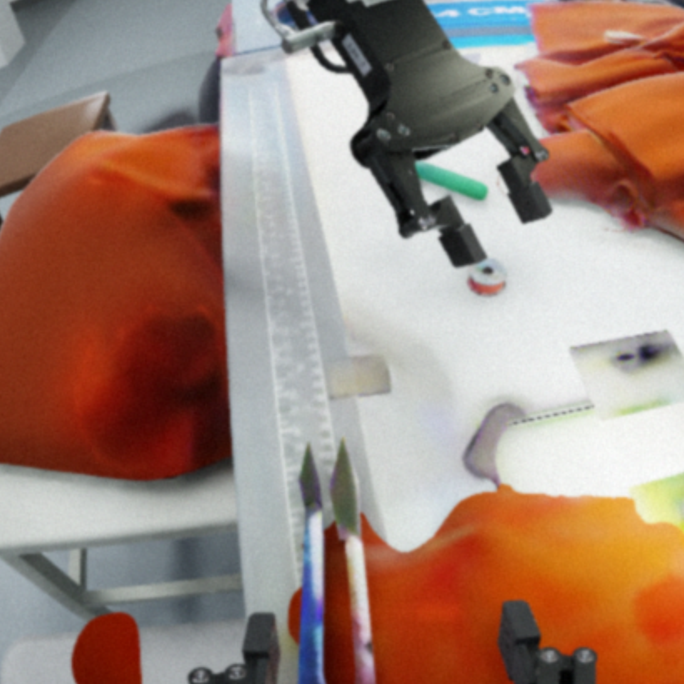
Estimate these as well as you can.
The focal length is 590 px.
closer one (the sewing machine slide plate near x=613, y=377, the spot at pixel x=639, y=147) = The sewing machine slide plate near x=613, y=377.
farther object (the spot at pixel x=447, y=401 | the spot at pixel x=354, y=563) = The spot at pixel x=447, y=401.
how much farther the spot at pixel x=184, y=144 is than the spot at pixel x=486, y=649 = 53.0 cm.
the spot at pixel x=60, y=301 depth from viewpoint = 62.4 cm.
estimated 3D distance, the spot at pixel x=639, y=147 to the sewing machine slide plate near x=613, y=377 = 15.4 cm.
